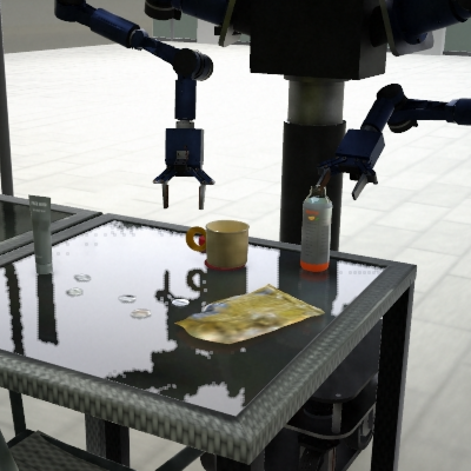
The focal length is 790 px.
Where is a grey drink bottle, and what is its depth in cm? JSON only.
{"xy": [322, 217], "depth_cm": 158.8}
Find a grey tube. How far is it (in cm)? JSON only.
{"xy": [42, 231], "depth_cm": 157.7}
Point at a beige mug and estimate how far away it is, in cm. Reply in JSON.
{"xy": [225, 233], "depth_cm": 160.6}
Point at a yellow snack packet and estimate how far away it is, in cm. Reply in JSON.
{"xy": [214, 319], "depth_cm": 135.5}
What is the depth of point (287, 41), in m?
1.89
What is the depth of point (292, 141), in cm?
196.9
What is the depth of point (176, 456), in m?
1.15
